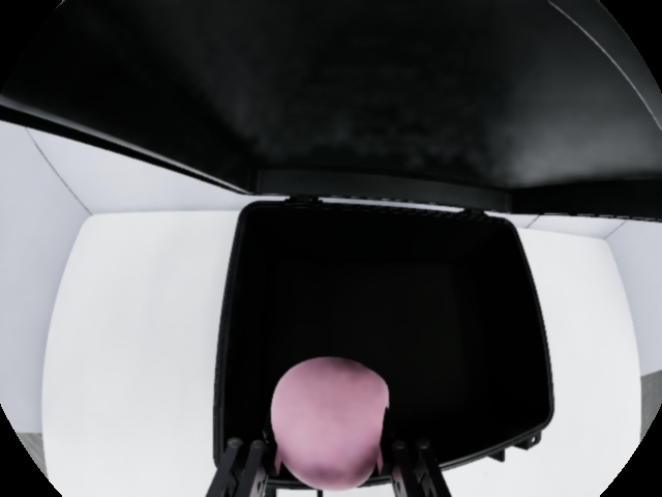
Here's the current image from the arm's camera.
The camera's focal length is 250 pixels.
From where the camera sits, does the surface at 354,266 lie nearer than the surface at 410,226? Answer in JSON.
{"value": false}
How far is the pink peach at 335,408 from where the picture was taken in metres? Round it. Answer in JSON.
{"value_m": 0.08}
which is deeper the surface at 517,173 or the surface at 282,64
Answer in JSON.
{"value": "surface at 517,173"}
